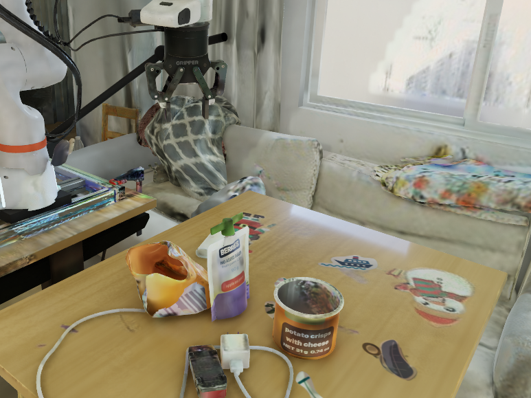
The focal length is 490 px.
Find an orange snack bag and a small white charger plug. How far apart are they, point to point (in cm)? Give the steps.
Orange snack bag: pixel (169, 294), depth ≈ 60.6 cm
Small white charger plug: pixel (237, 343), depth ≈ 55.2 cm
Offset in the image plane ≈ 9.4 cm
Depth offset = 60.6 − 55.2 = 5.4 cm
Straight-line distance = √(offset in the image plane² + depth offset²) = √(9.4² + 5.4²) = 10.8 cm
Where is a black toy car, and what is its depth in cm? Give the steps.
Pixel: (202, 372)
Edge pixels: (192, 376), (222, 369)
Span in pixels = √((222 − 192)² + (376 − 369)²) = 31 px
Actual span ≈ 3.2 cm
Depth = focal length × actual span ÷ span in pixels = 490 × 3.2 ÷ 31 = 50.6 cm
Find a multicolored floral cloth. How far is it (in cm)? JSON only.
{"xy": [469, 196], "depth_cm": 180.6}
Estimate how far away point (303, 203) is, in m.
2.255
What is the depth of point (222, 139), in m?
2.427
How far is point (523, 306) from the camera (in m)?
1.419
